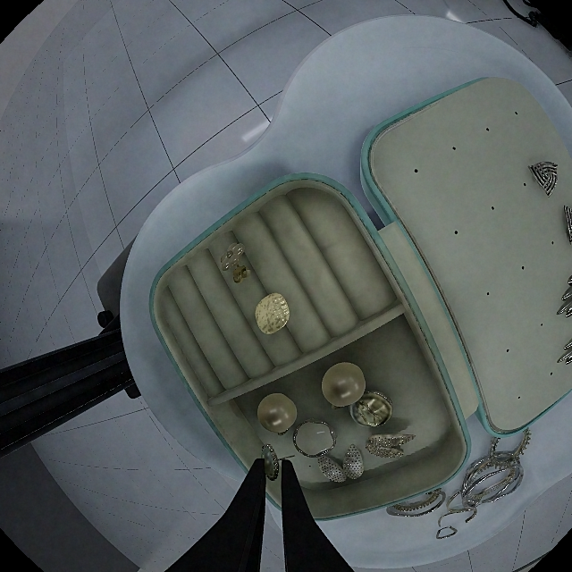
> Depth estimate for the pearl earring near (x=272, y=407), please.
a) 0.109 meters
b) 0.342 meters
c) 0.608 meters
d) 0.193 meters
a
> Which one is more in the foreground, point (x=403, y=175) or the butterfly earring near (x=353, y=461)?
a) point (x=403, y=175)
b) the butterfly earring near (x=353, y=461)
a
> depth of point (x=508, y=429)
a) 0.078 meters
b) 0.125 meters
a
> Which object, the round clip-on earring near (x=378, y=404) or point (x=66, y=410), has more distance to the camera?
a) the round clip-on earring near (x=378, y=404)
b) point (x=66, y=410)
b
> Estimate the true distance between the gold textured earring near (x=277, y=309) and the round clip-on earring near (x=378, y=404).
a) 0.097 meters
b) 0.066 meters
b
> dist the pearl earring near (x=272, y=407) to the butterfly earring near (x=353, y=461)?
a) 0.123 meters
b) 0.269 meters
c) 0.056 meters
c
> What is the depth value of the gold textured earring near (x=277, y=309)?
a) 0.185 meters
b) 0.095 meters
b
> I'm wondering how far point (x=403, y=175) is from point (x=531, y=415).
a) 0.130 meters
b) 0.248 meters
c) 0.068 meters
d) 0.035 meters
a
